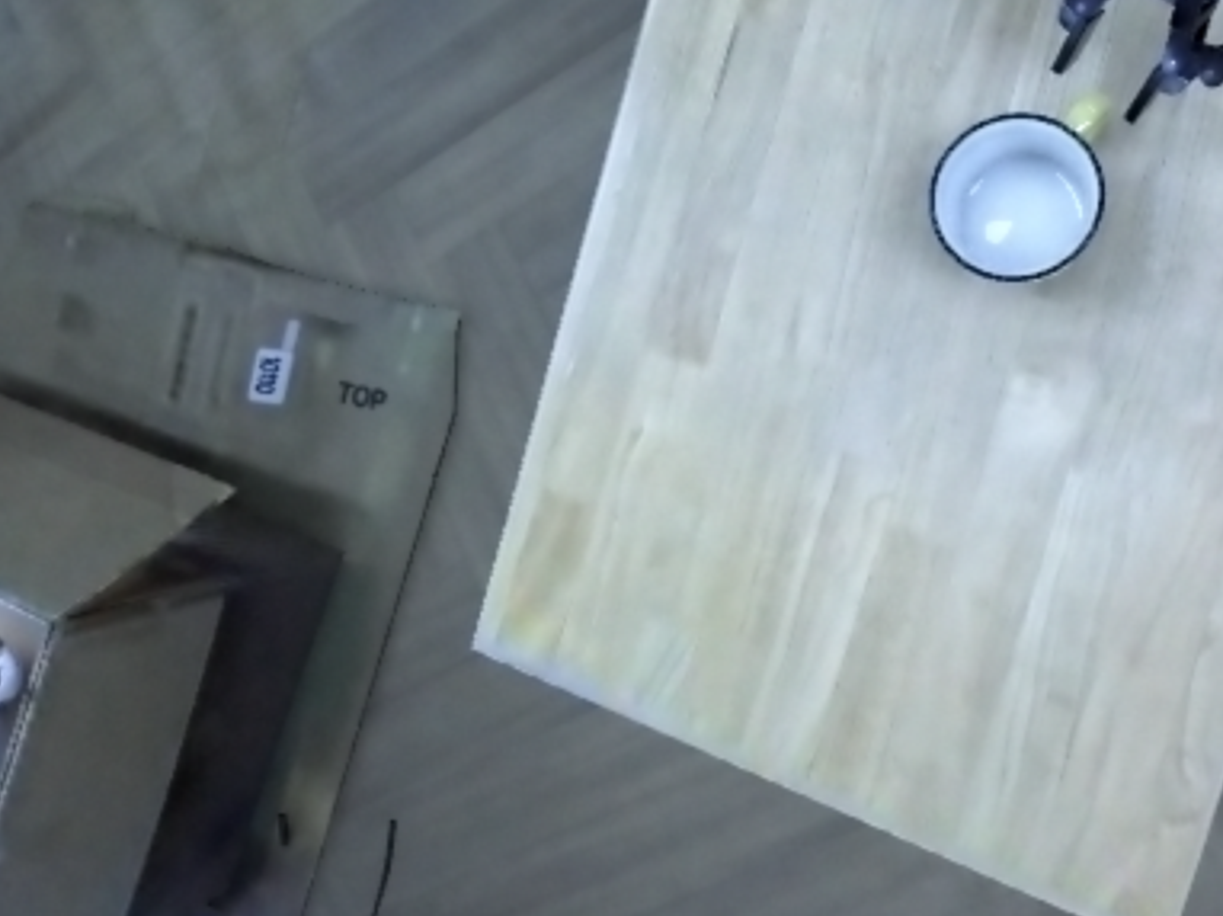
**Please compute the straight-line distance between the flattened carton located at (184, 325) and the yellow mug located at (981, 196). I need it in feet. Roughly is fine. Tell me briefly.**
Approximately 5 feet.

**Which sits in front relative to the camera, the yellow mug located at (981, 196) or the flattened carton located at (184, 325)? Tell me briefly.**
Going with the yellow mug.

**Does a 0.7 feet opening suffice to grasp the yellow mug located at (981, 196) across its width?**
yep

